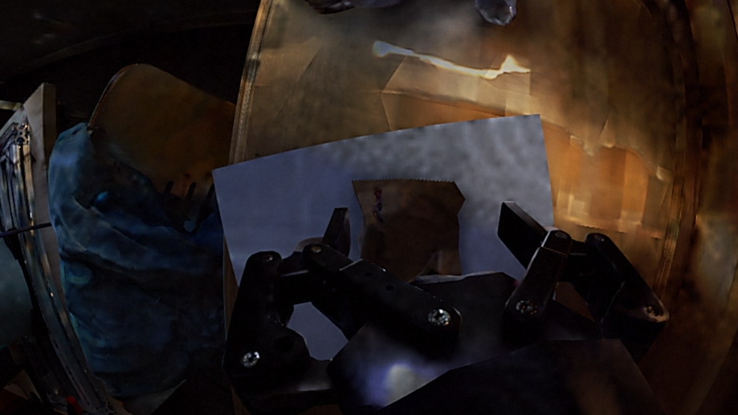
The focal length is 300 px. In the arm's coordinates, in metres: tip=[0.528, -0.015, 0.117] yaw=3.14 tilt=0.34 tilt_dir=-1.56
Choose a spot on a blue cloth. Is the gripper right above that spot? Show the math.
Blue cloth: at (121, 271)
Spot straight below the gripper: (414, 202)
Offset right in the image: about -0.260 m
Offset up in the image: about -0.046 m
Image right, in the arm's axes = (cos(yaw), sin(yaw)) = (cos(3.14), sin(3.14)) = (-1.000, 0.002)
Image up, in the arm's axes = (-sin(yaw), cos(yaw)) = (-0.002, -1.000)
Move = offset right * image right + offset up * image up = -0.260 * (-1.000, 0.002) + (-0.046) * (-0.002, -1.000) = (0.260, 0.045) m
New position = tip + move = (0.528, -0.015) + (0.260, 0.045) = (0.788, 0.030) m
Length of the move = sqrt(0.260^2 + 0.045^2) = 0.264 m
Lined up (within 0.02 m)? 0.264 >= 0.02, so no
